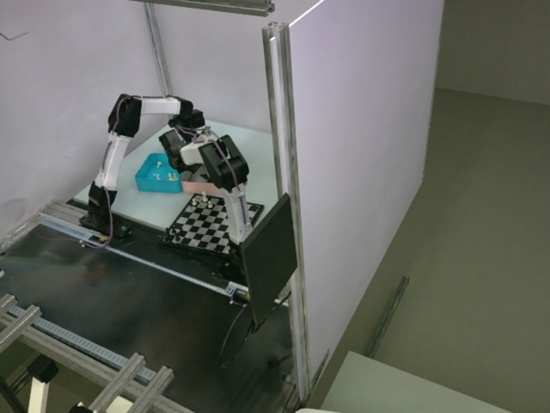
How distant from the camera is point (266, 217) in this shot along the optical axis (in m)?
0.850

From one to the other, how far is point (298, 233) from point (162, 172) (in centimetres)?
125.9

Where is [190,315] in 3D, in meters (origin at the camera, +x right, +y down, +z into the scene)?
(-0.251, 0.322, 1.570)

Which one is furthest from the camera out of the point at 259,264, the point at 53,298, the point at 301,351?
the point at 53,298

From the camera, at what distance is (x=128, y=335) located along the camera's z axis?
5.021ft

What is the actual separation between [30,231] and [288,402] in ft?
3.853

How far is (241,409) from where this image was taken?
4.346 ft

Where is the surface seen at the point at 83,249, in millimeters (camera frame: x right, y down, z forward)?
(-662, 147, 1833)

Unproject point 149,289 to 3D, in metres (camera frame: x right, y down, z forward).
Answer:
(-0.393, 0.260, 1.662)

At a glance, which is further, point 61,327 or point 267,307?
point 61,327

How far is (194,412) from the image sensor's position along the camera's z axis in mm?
1327

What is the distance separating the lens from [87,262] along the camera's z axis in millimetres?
1778

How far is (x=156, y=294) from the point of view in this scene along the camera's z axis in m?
1.643

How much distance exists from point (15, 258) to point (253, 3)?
1431 mm

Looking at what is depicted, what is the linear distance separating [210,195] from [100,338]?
26.58 inches

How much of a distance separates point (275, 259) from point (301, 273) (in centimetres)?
19.5

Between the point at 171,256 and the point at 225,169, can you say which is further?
the point at 171,256

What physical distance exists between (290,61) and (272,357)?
2.934ft

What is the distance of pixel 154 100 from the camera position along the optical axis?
183.2 cm

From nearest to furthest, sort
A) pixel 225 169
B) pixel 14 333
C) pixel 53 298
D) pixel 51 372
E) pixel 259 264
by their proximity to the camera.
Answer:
pixel 259 264 → pixel 51 372 → pixel 225 169 → pixel 14 333 → pixel 53 298

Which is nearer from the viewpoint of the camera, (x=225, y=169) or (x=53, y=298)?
(x=225, y=169)

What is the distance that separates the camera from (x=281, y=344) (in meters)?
1.465

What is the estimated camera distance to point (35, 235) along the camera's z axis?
75.19 inches
